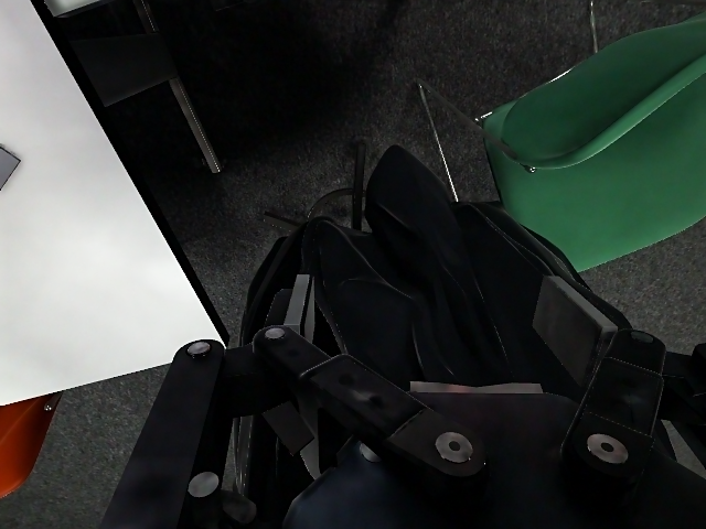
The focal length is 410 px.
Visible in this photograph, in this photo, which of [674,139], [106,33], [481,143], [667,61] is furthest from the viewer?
[481,143]

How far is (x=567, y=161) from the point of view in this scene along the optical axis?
0.479m

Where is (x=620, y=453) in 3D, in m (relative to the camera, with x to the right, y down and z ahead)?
(0.045, 0.032, 0.068)

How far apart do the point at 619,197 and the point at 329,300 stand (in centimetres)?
67.7

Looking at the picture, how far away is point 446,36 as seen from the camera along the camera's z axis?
1066 mm

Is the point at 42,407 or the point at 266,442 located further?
the point at 42,407

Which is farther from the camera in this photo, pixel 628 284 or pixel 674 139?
pixel 628 284

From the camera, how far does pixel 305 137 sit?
3.822 feet

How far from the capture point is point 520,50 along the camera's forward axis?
43.23 inches

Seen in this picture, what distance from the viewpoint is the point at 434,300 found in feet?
1.790

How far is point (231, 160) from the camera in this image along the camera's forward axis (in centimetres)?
118.0

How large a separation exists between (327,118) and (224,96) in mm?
278

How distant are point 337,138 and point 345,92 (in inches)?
4.97

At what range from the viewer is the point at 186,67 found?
1.049 meters

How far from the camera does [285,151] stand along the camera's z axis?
1181mm

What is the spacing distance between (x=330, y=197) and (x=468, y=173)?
439mm

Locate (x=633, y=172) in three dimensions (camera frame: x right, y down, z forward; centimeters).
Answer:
(57.5, -18.9, 83.7)

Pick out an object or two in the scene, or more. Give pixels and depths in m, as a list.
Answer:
- green chair [632, 133]: 0.809 m
- dark coat stand [355, 212]: 1.139 m
